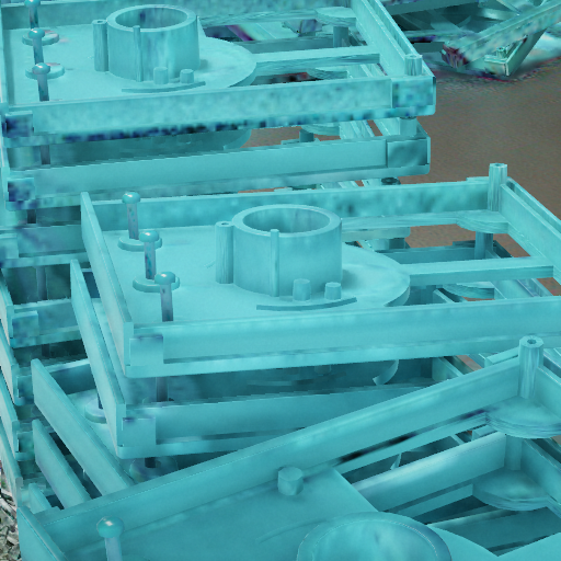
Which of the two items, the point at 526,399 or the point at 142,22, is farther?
the point at 142,22

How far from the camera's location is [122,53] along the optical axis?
0.504 meters

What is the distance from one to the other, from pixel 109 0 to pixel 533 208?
0.160 m

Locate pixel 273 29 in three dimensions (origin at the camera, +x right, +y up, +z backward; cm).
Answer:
(-0.3, 11.6, -84.0)

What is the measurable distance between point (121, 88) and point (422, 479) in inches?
7.04

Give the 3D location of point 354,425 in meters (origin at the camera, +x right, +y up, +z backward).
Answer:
(0.014, -0.028, -0.347)

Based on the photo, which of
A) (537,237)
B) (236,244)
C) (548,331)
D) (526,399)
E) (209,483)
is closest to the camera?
(209,483)

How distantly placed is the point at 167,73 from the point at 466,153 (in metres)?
0.324

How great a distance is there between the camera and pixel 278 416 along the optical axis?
0.385 metres

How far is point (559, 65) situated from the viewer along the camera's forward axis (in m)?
0.911

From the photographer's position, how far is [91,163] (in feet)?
1.559

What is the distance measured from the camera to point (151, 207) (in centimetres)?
46.1

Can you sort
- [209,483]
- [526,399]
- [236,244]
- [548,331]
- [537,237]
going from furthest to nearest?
1. [537,237]
2. [236,244]
3. [548,331]
4. [526,399]
5. [209,483]

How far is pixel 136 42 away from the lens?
49.9cm

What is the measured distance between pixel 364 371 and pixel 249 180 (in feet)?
0.278

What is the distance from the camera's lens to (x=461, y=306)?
1.271 feet

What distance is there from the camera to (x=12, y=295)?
50.0cm

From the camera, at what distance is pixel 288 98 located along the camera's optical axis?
18.77 inches

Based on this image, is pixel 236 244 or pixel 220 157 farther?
pixel 220 157

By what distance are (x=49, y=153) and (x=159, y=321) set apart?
4.31 inches

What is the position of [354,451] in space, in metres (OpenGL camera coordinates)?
(0.014, -0.033, -0.350)

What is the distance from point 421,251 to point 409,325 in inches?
3.70

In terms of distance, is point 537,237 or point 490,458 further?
point 537,237
